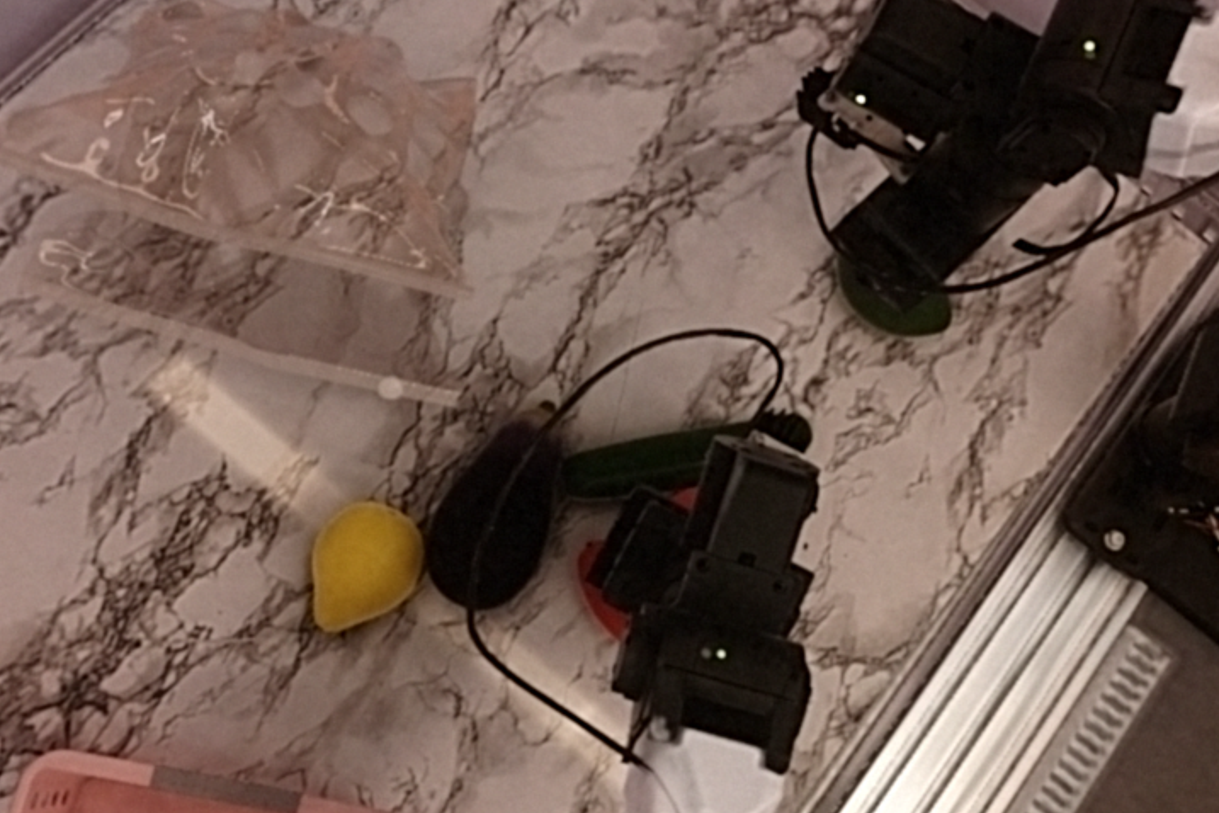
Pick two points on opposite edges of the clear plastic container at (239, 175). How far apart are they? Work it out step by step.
Physical size ≈ 23.2 cm
Opposite edges: (15, 115), (446, 232)
Size in pixels = sqrt((446 - 15)^2 + (232 - 115)^2) = 447 px
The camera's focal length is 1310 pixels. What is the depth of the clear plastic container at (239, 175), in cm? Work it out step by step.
Depth = focal length * physical size / size in pixels = 1310 * 23.2 / 447 = 68.0 cm
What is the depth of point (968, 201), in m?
0.71
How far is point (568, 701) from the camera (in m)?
0.84
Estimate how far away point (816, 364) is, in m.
0.93
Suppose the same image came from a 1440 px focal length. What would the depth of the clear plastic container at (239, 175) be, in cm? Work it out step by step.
Depth = focal length * physical size / size in pixels = 1440 * 23.2 / 447 = 74.7 cm
